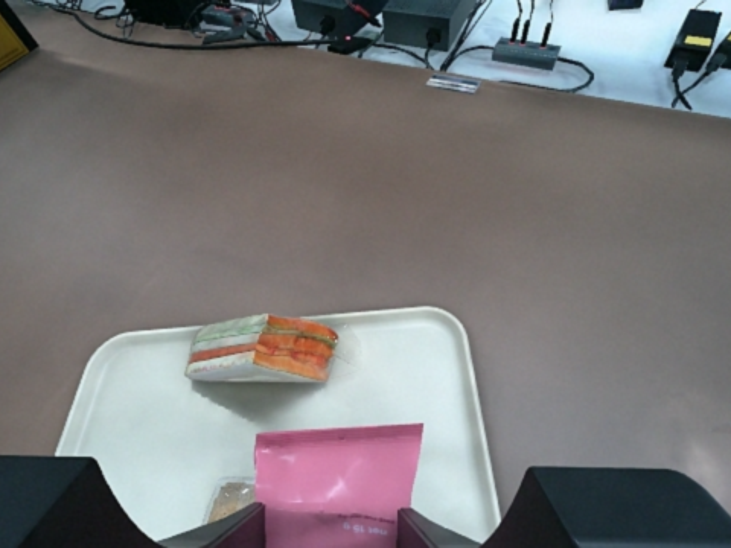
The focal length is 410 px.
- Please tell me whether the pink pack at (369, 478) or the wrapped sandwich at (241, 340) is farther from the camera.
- The wrapped sandwich
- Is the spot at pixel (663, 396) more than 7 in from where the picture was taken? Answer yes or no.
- Yes
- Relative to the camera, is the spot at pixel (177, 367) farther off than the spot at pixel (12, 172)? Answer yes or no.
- No
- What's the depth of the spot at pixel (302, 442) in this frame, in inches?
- 5.5 in
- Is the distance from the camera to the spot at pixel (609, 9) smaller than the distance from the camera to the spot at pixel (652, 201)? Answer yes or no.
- No
